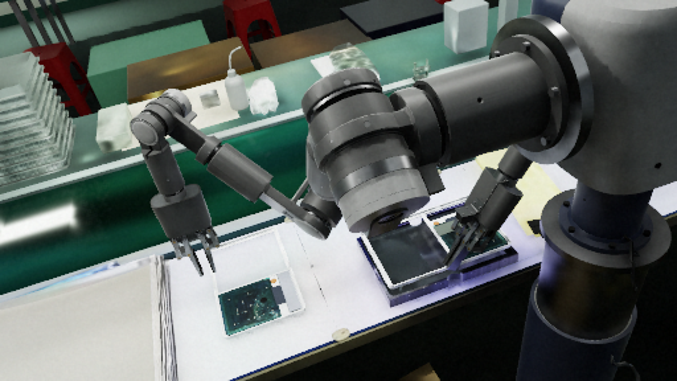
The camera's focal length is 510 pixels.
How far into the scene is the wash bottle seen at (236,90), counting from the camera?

approximately 1653 mm

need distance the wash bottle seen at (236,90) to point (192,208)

approximately 811 mm

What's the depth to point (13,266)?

approximately 1255 mm

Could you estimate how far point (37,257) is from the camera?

approximately 1271 mm

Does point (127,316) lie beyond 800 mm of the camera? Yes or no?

yes

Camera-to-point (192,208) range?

approximately 930 mm

